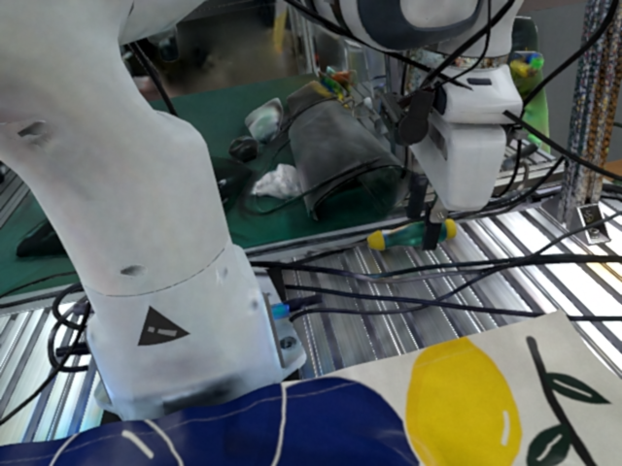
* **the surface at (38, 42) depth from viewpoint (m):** 0.208
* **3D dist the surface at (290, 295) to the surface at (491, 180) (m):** 0.245
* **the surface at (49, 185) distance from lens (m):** 0.269
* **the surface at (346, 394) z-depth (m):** 0.390
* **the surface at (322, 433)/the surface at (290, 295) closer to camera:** surface at (322, 433)
